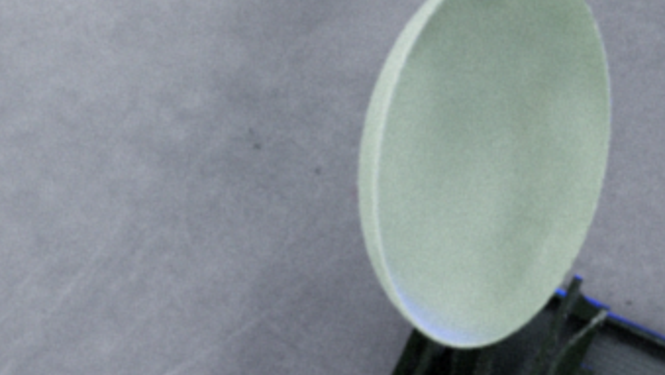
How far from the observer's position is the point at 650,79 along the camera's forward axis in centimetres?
62.4

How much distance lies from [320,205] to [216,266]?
0.087m

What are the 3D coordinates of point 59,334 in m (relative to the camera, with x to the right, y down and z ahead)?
(-0.198, 0.107, 0.621)

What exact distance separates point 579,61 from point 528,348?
0.191 metres

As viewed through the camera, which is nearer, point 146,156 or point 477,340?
point 477,340

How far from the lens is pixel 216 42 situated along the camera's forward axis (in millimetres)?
683

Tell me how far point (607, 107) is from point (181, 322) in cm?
31.9

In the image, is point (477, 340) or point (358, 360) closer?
point (477, 340)

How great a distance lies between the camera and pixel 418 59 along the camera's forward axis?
1.351 ft

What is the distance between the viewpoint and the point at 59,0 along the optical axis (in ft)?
2.353

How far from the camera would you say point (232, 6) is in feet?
2.270

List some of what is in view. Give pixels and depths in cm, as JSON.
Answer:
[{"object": "green plate", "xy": [483, 77], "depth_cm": 44.9}]

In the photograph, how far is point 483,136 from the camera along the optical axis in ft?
1.500

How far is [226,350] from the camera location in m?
0.601

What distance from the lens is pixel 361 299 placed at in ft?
1.968

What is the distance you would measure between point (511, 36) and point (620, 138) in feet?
0.632

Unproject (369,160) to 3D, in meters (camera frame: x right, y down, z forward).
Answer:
(0.016, -0.012, 0.371)

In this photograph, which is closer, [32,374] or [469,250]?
[469,250]
